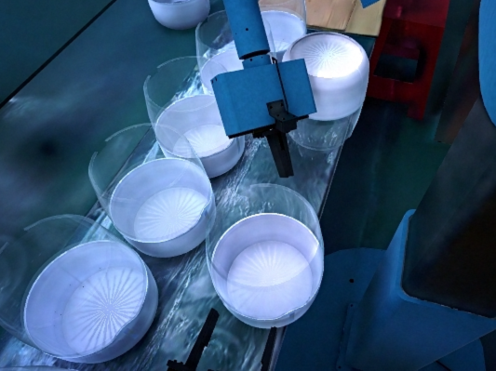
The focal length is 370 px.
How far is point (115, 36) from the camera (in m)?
0.986
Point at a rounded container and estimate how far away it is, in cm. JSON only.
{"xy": [153, 161], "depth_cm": 61.8}
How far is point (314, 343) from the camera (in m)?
0.968
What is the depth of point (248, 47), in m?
0.515
